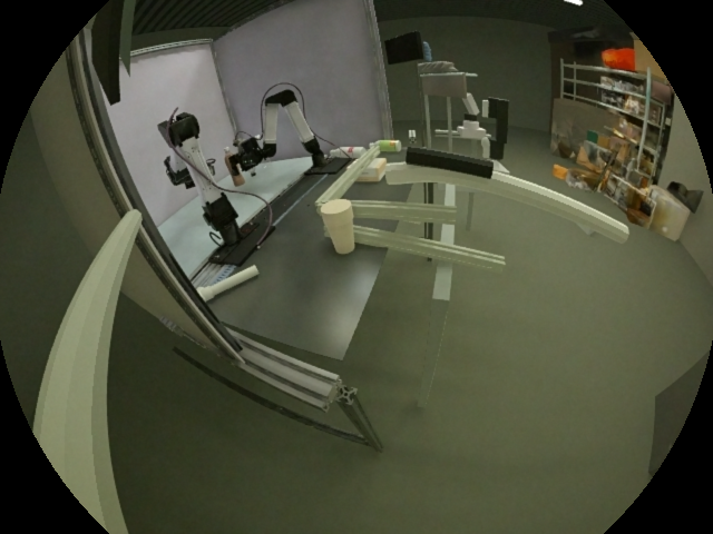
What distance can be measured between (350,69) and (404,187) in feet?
2.56

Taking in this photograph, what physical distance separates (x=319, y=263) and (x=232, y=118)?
4.857 ft

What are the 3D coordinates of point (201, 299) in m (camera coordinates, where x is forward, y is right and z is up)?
(0.325, -0.233, -0.049)

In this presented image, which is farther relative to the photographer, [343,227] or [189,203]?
[189,203]

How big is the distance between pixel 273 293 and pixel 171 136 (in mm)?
498

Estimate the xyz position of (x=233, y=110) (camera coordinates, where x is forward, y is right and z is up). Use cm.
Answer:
(132.7, -83.5, 106.2)

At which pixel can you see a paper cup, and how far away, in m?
(339, 227), 0.530 m

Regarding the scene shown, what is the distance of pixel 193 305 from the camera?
29.9cm

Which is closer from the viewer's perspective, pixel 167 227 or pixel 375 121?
pixel 167 227

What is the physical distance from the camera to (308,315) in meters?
0.46

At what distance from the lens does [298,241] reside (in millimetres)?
662

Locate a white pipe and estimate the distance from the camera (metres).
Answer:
(235, 278), 0.548 metres

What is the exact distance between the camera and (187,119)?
48.2cm

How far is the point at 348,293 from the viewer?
49.0 centimetres

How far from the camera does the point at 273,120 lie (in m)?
0.90

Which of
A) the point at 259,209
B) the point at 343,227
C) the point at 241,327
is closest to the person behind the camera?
the point at 241,327

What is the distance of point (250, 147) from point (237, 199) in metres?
0.25

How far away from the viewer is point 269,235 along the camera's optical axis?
714 mm

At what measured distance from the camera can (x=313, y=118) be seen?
1.25 m
